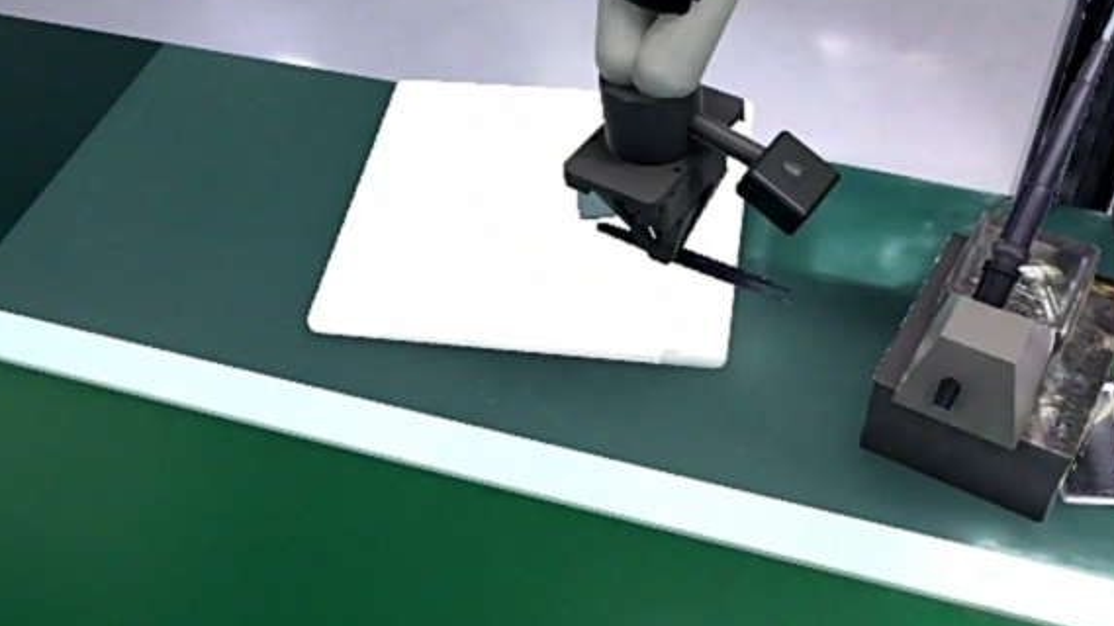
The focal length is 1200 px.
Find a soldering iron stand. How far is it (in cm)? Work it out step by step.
Position in the image: (966, 351)
Opposite edges: (940, 298), (1060, 354)
Span in the image = √((1060 − 940)² + (354 − 298)²) = 132 px
Real span ≈ 7.6 cm
Distance = focal length × real span / span in the image = 1200 × 7.6 / 132 = 69.1 cm
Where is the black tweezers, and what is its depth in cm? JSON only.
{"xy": [686, 261], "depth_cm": 75.4}
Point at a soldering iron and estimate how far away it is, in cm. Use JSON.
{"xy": [1046, 167], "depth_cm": 67.0}
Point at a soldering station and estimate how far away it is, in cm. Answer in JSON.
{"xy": [1042, 472], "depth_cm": 69.1}
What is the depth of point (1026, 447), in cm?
68.2
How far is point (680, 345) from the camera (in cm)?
81.8
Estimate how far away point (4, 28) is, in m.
1.11
